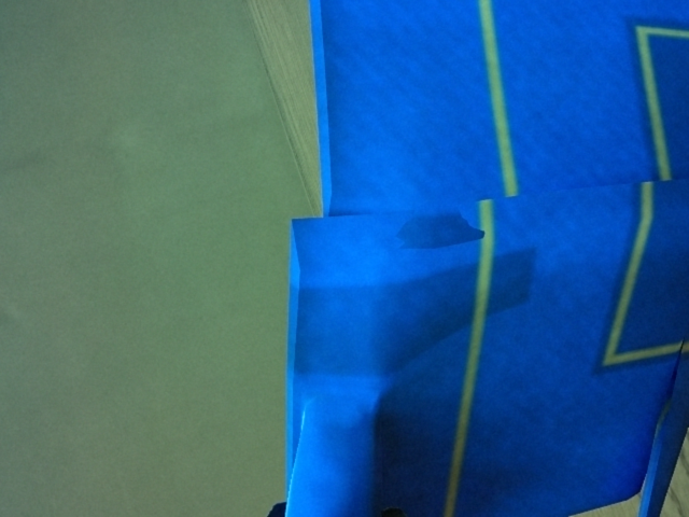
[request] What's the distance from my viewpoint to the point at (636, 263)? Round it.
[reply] 11 centimetres
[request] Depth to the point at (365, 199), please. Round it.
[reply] 9 centimetres
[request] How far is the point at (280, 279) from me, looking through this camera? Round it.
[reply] 50 centimetres
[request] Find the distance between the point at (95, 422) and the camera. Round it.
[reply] 43 centimetres
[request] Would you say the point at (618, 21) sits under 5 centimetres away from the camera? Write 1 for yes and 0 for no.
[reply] 0
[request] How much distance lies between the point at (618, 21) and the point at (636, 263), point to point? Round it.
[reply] 5 centimetres
